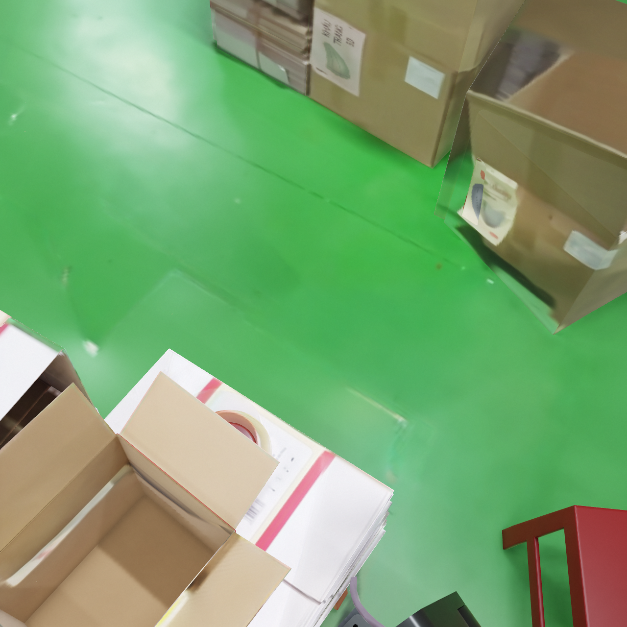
Tell me the distance from the viewpoint to the spot at (573, 542). Give it in cm.
Approx. 124.0 centimetres.
Tell me the distance from the viewpoint to the spot at (117, 419). Give it in cm.
Approx. 102.5 centimetres.
Tell me the distance from the viewpoint to the spot at (197, 470). Give it in cm.
Approx. 77.1 centimetres.
Tell me the distance from the viewpoint to the spot at (217, 573). Give it in cm.
Approx. 71.8 centimetres.
Tell me the distance from the viewpoint to the spot at (254, 582). Give it in cm.
Approx. 69.5 centimetres.
Tell me the distance from the viewpoint to the spot at (102, 553). Give it in cm.
Approx. 92.6 centimetres.
From this vantage point, how far off is the spot at (625, 595)? Give it in cm.
Approx. 118.5 centimetres.
